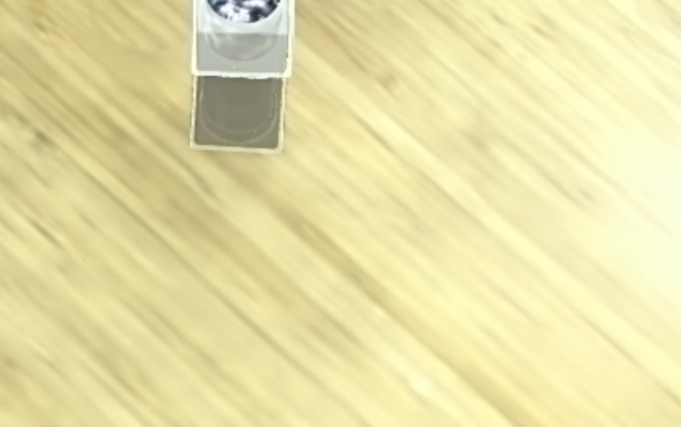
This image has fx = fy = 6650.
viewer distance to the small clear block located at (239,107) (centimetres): 249
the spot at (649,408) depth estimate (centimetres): 246
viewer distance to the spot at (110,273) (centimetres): 248
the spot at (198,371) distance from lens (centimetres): 246
